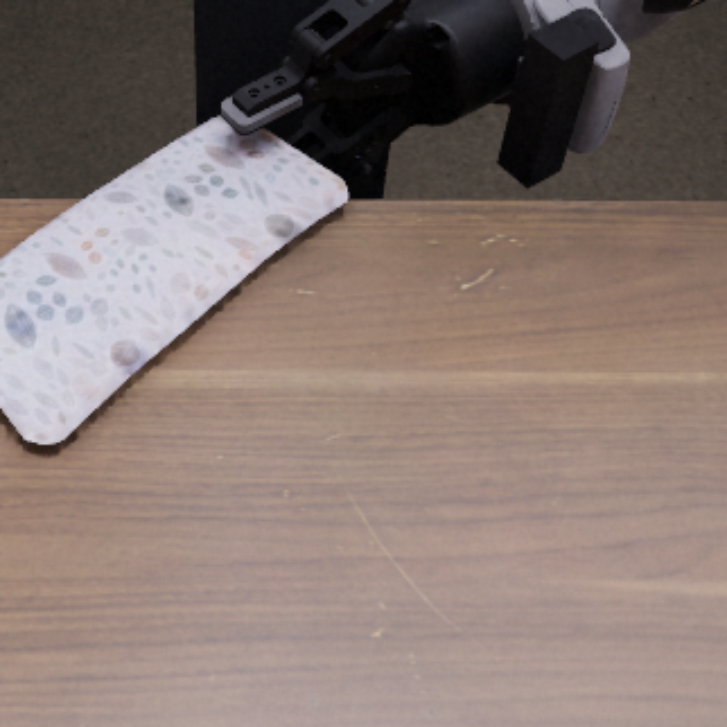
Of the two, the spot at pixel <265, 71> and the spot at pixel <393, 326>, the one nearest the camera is the spot at pixel <393, 326>.
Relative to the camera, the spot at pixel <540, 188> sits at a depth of 75.5 inches.
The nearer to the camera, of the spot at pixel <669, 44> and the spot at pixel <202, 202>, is the spot at pixel <202, 202>.
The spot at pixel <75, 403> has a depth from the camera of 22.1 inches.
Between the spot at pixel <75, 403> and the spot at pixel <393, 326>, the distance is 6.1 inches.
